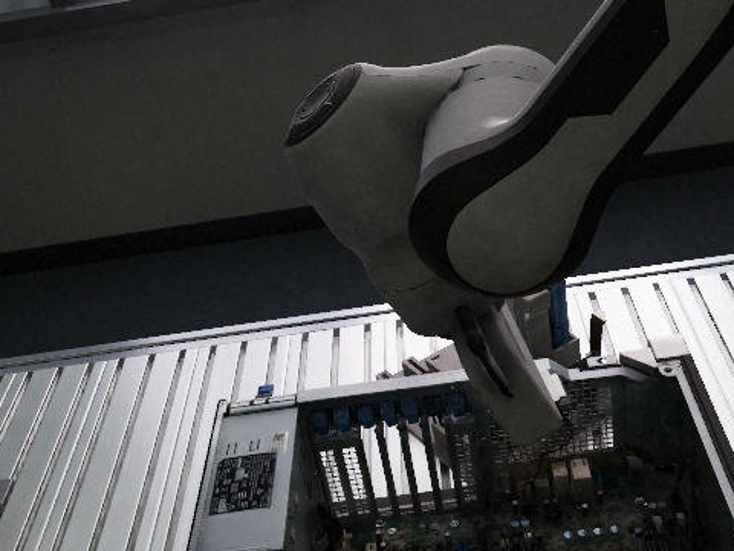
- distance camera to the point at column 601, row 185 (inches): 20.7
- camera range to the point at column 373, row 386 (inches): 34.9
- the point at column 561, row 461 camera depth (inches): 37.0
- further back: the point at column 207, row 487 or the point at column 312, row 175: point at column 207, row 487
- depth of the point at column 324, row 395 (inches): 35.0
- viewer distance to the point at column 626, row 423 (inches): 35.9
